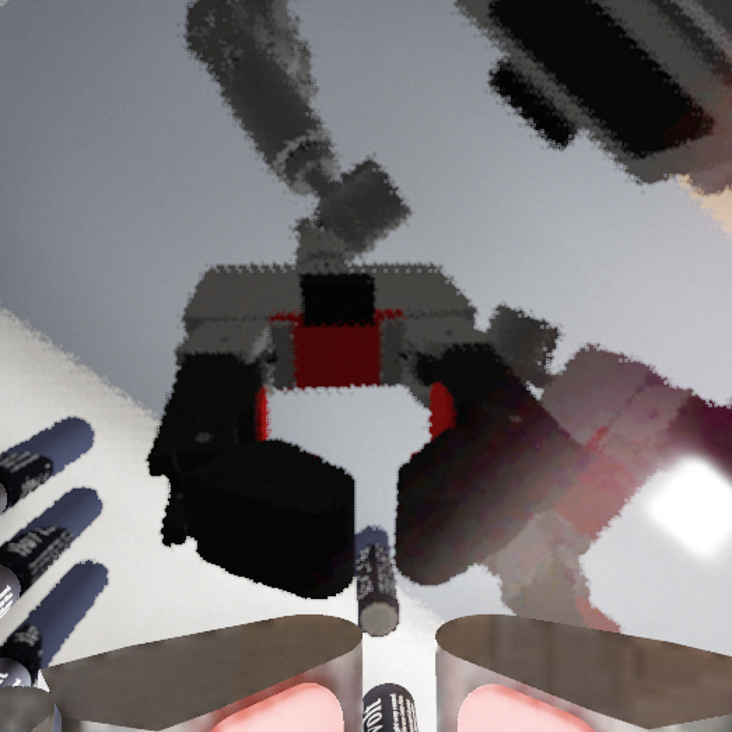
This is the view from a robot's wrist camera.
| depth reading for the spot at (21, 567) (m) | 0.148 |
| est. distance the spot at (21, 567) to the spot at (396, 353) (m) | 0.110 |
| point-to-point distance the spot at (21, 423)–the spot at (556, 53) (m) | 0.156 |
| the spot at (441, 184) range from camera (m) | 0.134 |
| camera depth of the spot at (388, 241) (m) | 0.136 |
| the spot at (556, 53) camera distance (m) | 0.129 |
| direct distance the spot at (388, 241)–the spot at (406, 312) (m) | 0.018 |
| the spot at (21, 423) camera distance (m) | 0.141 |
